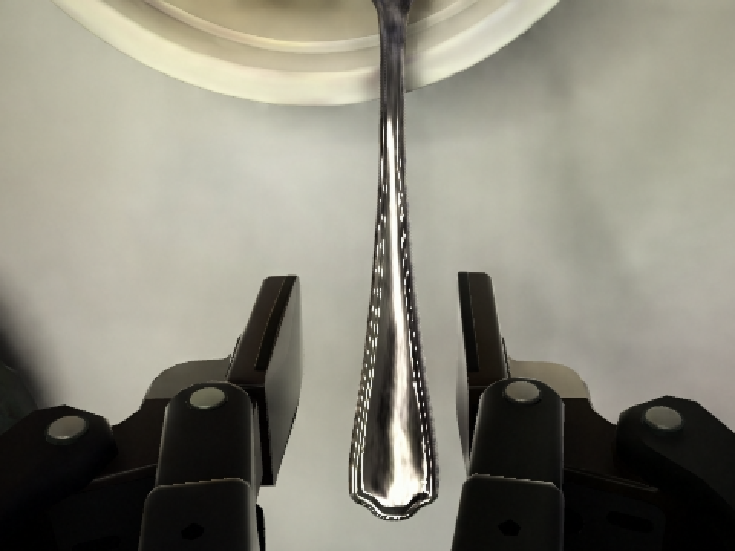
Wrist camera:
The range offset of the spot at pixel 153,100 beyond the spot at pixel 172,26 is 7cm.
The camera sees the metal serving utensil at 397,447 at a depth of 19cm.
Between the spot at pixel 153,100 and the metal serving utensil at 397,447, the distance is 14cm.
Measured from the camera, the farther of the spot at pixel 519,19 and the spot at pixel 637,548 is the spot at pixel 519,19.
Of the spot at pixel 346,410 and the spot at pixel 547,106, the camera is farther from the spot at pixel 346,410.
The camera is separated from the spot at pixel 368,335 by 19cm.
